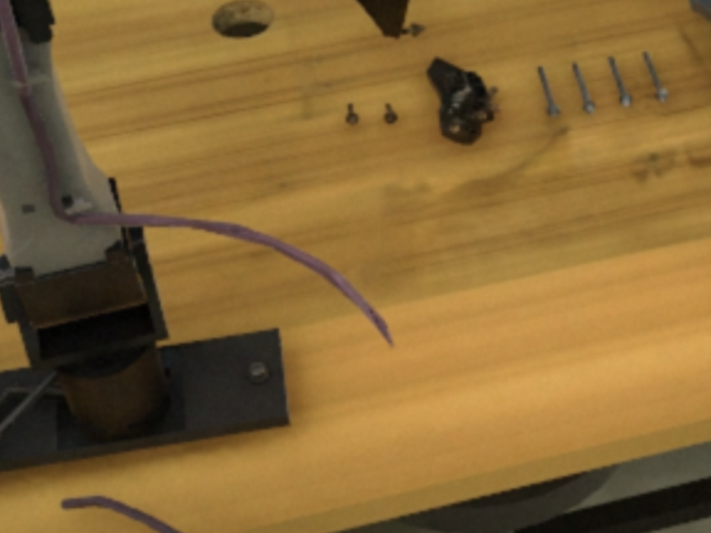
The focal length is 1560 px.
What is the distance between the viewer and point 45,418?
1009 mm

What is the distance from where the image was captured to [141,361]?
963 mm

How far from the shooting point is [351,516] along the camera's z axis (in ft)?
3.230

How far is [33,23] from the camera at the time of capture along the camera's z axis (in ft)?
2.447

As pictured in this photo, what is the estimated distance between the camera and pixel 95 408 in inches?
38.34

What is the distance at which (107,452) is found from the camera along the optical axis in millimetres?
996

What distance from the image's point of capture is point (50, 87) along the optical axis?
795 mm

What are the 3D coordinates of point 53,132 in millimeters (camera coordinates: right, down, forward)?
(-153, -69, 818)

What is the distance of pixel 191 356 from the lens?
3.382 ft

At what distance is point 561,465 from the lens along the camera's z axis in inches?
39.06
